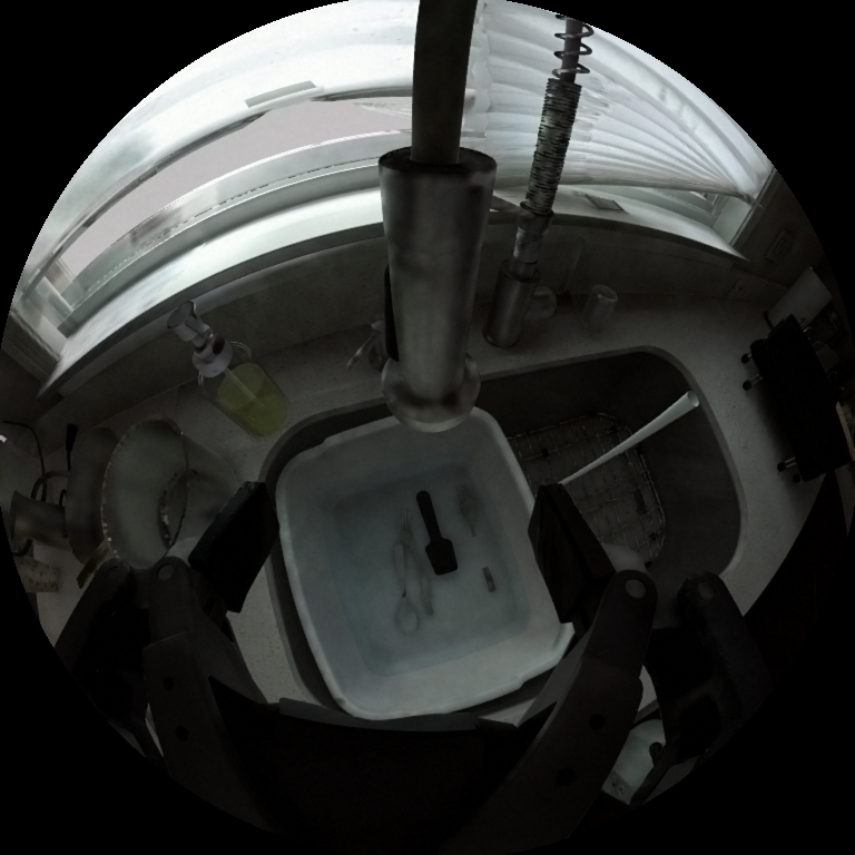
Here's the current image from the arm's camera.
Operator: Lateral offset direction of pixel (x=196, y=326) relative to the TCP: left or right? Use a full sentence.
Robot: To line up with pixel (x=196, y=326), the gripper must shift left.
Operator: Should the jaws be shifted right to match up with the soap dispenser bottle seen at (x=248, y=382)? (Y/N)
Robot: N
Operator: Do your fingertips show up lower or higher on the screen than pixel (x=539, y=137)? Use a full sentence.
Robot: In the picture, the fingertips appear lower than pixel (x=539, y=137).
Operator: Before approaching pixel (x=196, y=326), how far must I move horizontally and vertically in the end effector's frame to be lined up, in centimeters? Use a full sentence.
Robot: To line the gripper up with pixel (x=196, y=326) in its own frame, it should move 16.2 centimetres left and 5.6 centimetres up.
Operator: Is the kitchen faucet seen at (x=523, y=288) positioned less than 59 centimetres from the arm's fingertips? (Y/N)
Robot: Y
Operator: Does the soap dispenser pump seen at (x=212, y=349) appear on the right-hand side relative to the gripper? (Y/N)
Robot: N
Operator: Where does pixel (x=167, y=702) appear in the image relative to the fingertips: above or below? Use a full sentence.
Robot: In the image, pixel (x=167, y=702) is below the fingertips.
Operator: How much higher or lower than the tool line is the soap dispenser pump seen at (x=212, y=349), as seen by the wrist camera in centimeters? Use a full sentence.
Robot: Viewed through the wrist-mounted camera, the soap dispenser pump seen at (x=212, y=349) is displaced vertically from the gripper's boresight by 3.3 centimetres up.
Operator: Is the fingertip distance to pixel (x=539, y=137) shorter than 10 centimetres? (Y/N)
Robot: N
